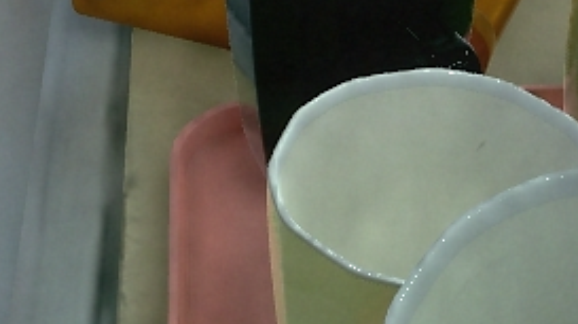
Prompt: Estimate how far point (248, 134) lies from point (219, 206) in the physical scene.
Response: 3.3 cm

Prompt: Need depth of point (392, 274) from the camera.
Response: 38.6 cm

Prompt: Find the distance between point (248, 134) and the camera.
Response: 45.2 cm

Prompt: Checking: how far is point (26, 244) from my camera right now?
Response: 48.5 cm

